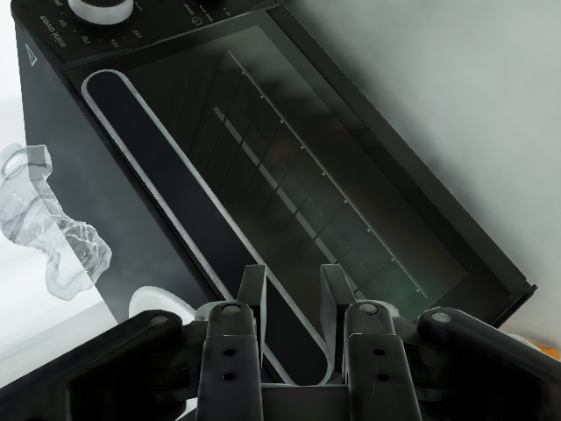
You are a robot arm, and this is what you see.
**Question:** Give me the direct distance from the crushed clear plastic bottle at [37, 230] to pixel [37, 32]. I need it in meters. Format: JSON
**Answer:** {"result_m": 0.139}

**Question:** Who is nearer to the camera, pixel [352, 414] or the crushed clear plastic bottle at [37, 230]? Format: JSON
**Answer:** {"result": "pixel [352, 414]"}

**Question:** In this picture, how far from the camera is pixel [37, 32]? I need it in meters. Format: JSON
**Answer:** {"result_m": 0.324}

